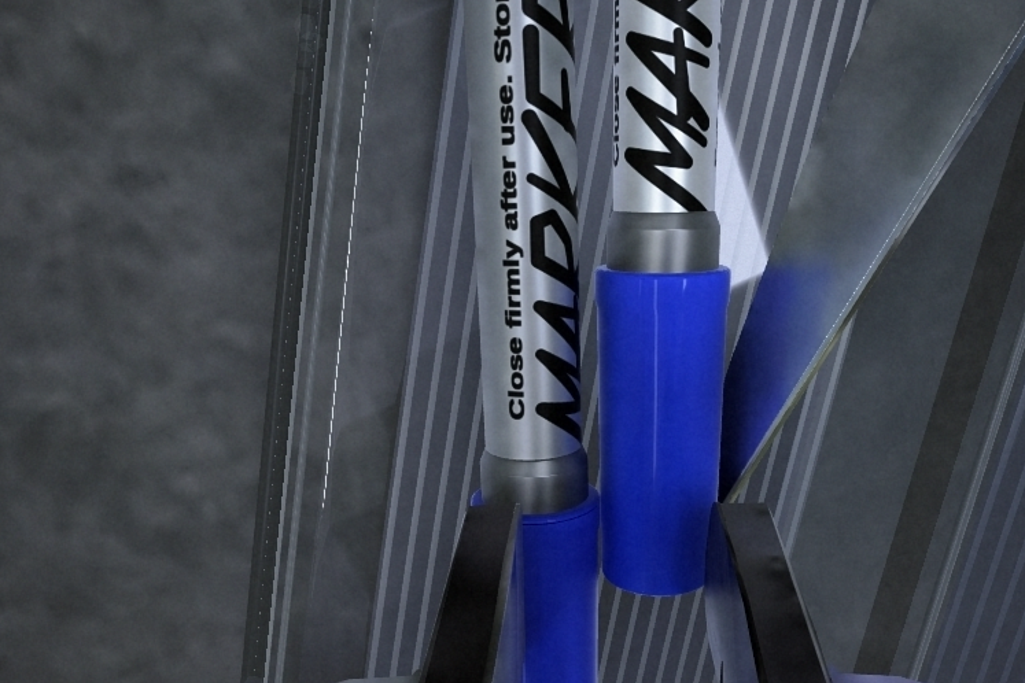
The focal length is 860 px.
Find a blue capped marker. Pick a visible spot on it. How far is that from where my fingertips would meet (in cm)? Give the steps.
Where the fingertips would meet: at (614, 573), depth ≈ 10.9 cm
Blue capped marker: at (537, 200), depth ≈ 9.9 cm
Forward = object depth - fingertip depth = 9.9 - 10.9 = -1.0 cm
Right of the fingertips ≈ -0.9 cm
Down from the fingertips ≈ -4.4 cm
Total distance = √(forward² + right² + down²) = √((-1.0)² + (-0.9)² + (-4.4)²) = 4.6 cm
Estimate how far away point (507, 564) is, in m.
0.091
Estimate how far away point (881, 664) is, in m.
0.155
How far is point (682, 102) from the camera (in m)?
0.098
